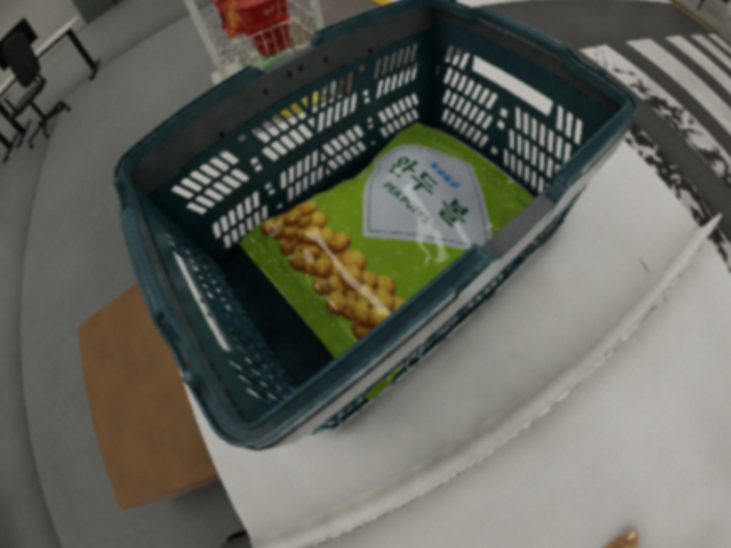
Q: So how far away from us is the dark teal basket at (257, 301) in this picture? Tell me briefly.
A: 29.8 cm or so.
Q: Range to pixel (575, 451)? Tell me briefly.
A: 21.5 cm from the camera.
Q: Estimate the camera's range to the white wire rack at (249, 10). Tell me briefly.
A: Roughly 57.8 cm.
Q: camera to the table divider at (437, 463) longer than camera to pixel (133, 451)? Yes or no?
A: No
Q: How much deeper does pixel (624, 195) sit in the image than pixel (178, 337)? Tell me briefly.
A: My estimate is 18.1 cm.
